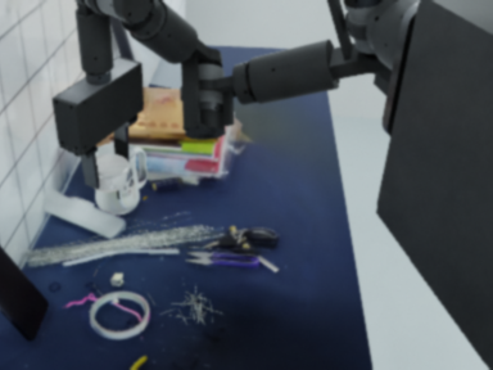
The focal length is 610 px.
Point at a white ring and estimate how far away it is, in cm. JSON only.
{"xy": [130, 334], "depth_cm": 87.2}
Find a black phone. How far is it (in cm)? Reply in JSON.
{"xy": [16, 306], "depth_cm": 86.3}
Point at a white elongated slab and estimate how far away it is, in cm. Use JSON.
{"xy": [91, 222], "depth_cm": 110.5}
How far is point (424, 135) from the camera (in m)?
0.580
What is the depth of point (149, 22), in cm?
83.0
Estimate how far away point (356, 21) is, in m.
0.813
